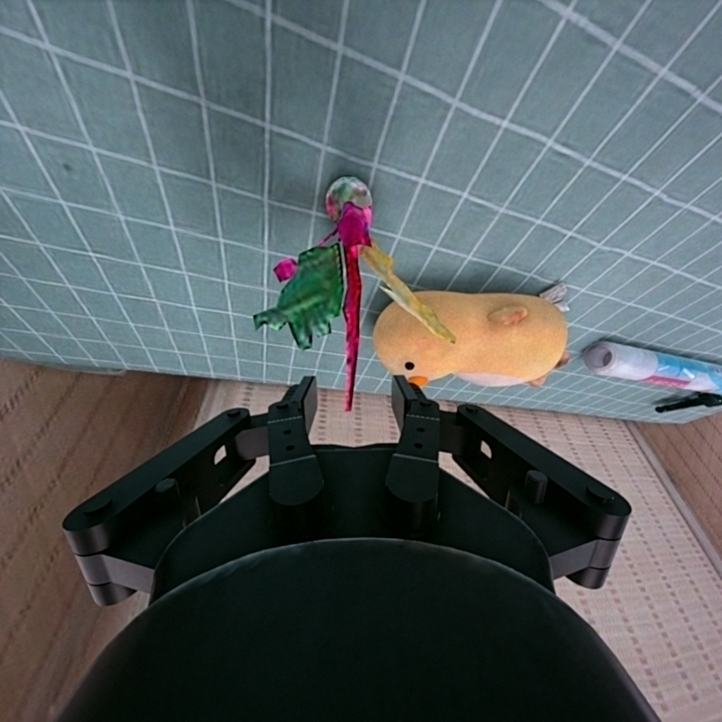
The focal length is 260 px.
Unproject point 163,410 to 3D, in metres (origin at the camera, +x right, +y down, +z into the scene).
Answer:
(-0.299, 0.075, 0.395)

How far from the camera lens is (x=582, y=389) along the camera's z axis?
1.604 ft

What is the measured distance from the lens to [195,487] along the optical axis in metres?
0.08

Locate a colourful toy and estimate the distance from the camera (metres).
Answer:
(352, 199), 0.199 metres

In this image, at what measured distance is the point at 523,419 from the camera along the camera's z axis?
555 mm

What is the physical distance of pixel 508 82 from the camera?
162 mm

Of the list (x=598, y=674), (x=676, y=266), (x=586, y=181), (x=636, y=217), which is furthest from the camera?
(x=676, y=266)

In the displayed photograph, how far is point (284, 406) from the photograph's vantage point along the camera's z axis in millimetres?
111

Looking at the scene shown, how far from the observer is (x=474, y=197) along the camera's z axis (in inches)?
8.43

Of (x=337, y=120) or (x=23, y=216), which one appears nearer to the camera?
(x=337, y=120)

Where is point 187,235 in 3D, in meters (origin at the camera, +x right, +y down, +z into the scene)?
(-0.155, -0.113, 0.233)

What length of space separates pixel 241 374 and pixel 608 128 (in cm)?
47.0

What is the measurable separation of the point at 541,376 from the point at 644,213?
0.545 feet

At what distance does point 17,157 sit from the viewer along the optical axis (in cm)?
18.5

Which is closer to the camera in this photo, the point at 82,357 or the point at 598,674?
the point at 598,674

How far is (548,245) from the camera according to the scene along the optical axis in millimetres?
251

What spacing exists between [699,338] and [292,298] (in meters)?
0.57

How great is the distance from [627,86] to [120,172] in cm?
35.0
